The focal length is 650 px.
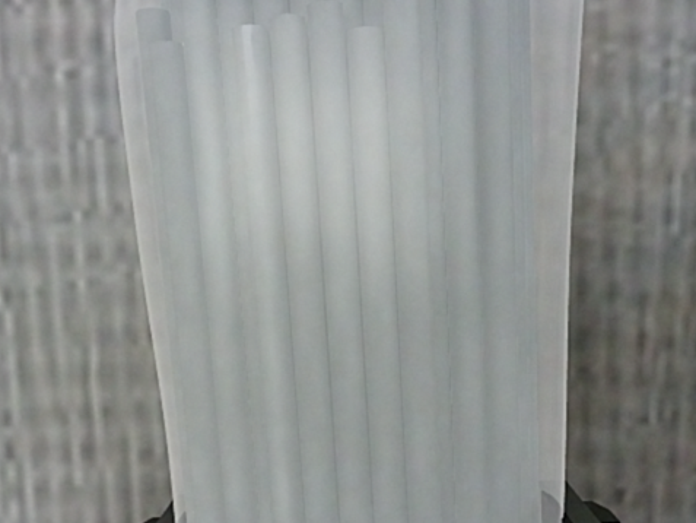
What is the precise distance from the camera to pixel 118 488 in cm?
18.3

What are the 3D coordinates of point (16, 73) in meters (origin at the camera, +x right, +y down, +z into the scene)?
(-0.089, -0.050, 0.180)

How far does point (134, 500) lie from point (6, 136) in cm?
10.7

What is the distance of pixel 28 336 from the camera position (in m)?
0.18

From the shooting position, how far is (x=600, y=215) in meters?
0.18

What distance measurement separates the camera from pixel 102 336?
18.2 cm

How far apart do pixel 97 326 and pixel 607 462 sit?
0.490 feet

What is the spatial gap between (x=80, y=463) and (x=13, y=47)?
0.12 m

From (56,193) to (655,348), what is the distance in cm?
17.1

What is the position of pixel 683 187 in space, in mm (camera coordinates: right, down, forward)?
(90, -19, 178)

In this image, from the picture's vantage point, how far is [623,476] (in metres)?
0.18

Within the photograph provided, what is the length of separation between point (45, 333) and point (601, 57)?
6.65 inches

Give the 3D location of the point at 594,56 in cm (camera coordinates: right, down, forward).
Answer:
(6.5, -5.3, 17.7)

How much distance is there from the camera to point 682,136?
0.18m

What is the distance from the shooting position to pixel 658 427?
0.591 feet

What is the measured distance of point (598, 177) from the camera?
178 millimetres

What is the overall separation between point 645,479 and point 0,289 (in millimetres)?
190

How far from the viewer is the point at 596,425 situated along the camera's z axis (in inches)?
7.10
